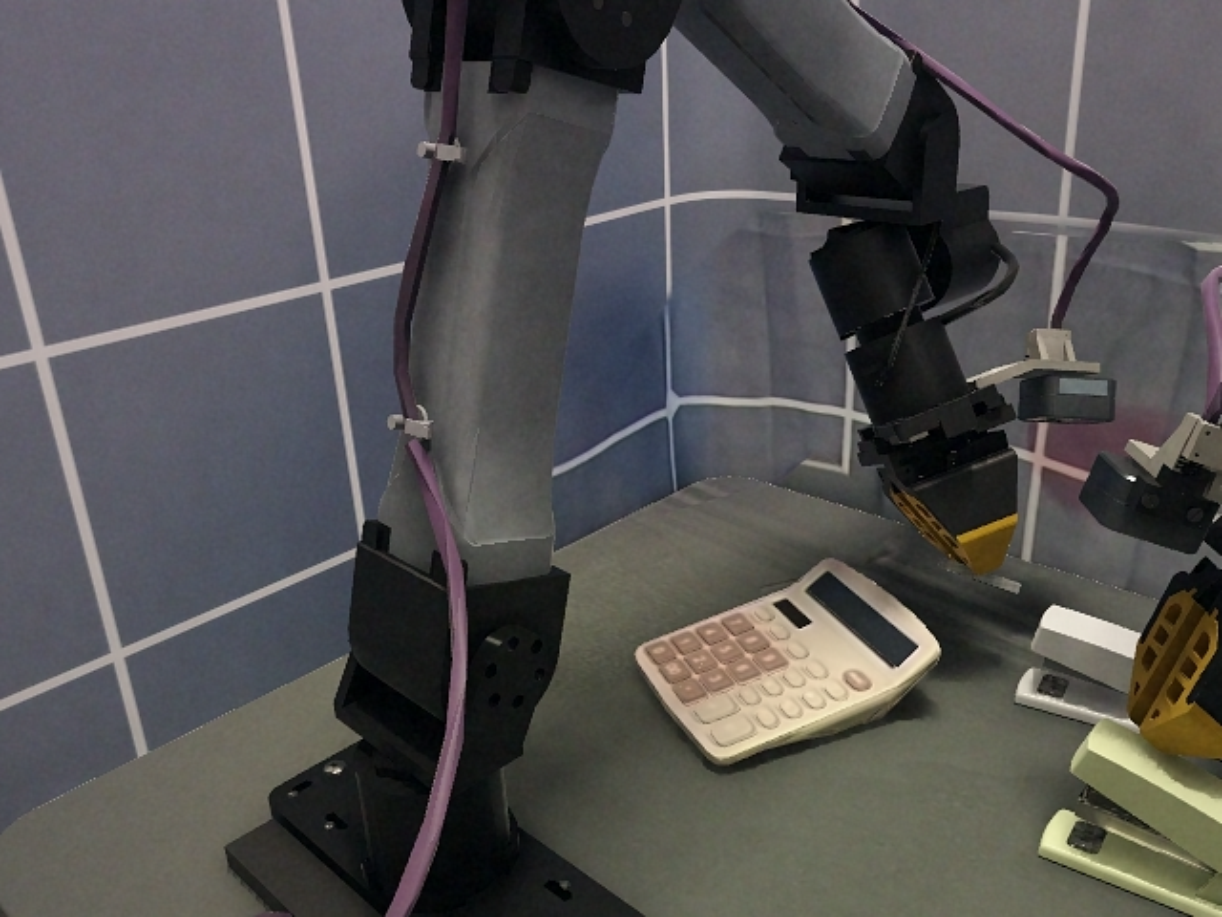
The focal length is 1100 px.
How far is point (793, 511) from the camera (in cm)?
84.8
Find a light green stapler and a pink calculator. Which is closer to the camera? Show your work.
Light green stapler: at (1159, 839), depth ≈ 46.8 cm
Pink calculator: at (823, 681), depth ≈ 60.1 cm
Comparison: 46.8 < 60.1
Closer: light green stapler
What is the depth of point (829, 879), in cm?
49.3
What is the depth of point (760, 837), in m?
0.519
